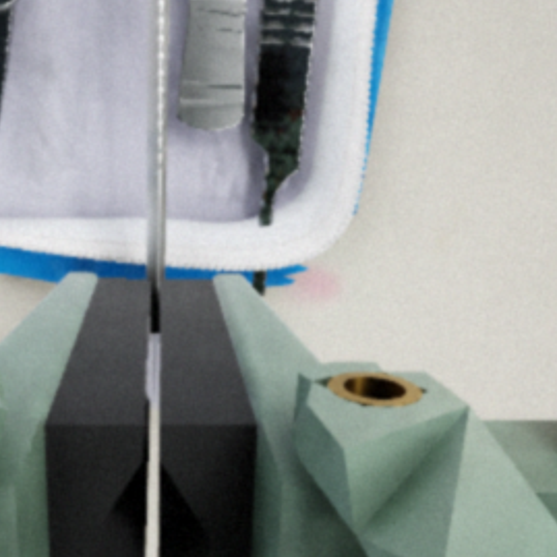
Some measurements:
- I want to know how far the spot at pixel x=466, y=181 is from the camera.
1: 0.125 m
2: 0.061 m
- 1
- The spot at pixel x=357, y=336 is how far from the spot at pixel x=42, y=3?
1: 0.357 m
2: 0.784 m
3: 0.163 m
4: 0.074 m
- 4
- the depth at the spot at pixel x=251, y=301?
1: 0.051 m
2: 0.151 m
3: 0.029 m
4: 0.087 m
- 4
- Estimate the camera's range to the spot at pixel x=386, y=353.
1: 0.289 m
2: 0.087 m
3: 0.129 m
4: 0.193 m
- 3
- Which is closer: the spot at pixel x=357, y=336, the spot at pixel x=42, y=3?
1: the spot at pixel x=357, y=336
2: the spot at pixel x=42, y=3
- 2
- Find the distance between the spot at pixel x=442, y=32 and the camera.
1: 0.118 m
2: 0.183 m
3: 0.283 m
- 1
